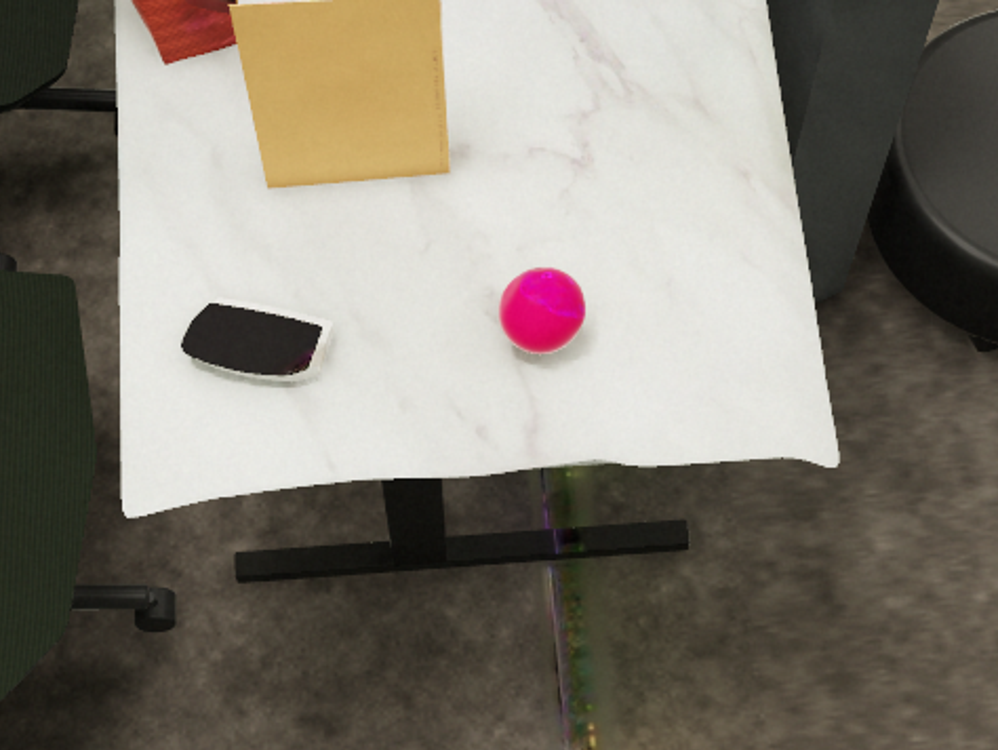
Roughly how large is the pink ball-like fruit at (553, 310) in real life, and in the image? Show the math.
Real size ≈ 7.5 cm
Opposite edges: (499, 310), (585, 310)
Size in the image = 585 - 499 = 86 px
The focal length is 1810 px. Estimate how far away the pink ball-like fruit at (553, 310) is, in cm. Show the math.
Depth = focal length × real size / size in the image = 1810 × 7.5 / 86 = 157.8 cm
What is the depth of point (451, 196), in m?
1.687
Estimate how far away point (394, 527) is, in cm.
215.4
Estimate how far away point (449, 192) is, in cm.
168.9
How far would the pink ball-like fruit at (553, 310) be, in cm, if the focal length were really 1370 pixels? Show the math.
Depth = focal length × real size / size in the image = 1370 × 7.5 / 86 = 119.5 cm
